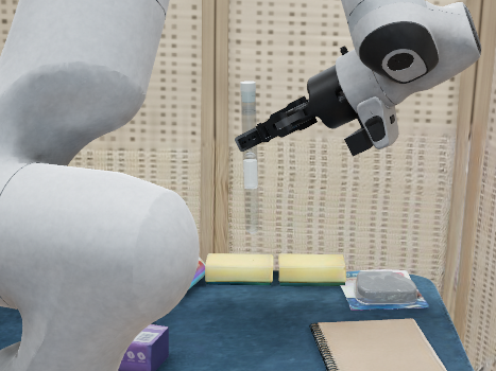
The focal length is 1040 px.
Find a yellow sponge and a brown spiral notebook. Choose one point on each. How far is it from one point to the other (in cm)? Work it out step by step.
Yellow sponge: pixel (311, 272), depth ≈ 168.2 cm
Brown spiral notebook: pixel (389, 343), depth ≈ 144.9 cm
Offset across the image ≈ 14.2 cm
Depth offset = 168.2 - 144.9 = 23.3 cm
Distance = √(offset across the image² + depth offset²) = √(14.2² + 23.3²) = 27.3 cm
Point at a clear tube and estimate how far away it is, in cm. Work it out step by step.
Location: (252, 176)
Edges: (249, 148), (252, 234)
Size in the image = √((252 - 249)² + (234 - 148)²) = 86 px
Physical size ≈ 12.1 cm
Distance from the camera = focal length · physical size / size in the image = 1040 · 12.1 / 86 = 146.3 cm
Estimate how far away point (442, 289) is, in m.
2.11
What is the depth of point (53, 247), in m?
0.71
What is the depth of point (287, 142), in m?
2.04
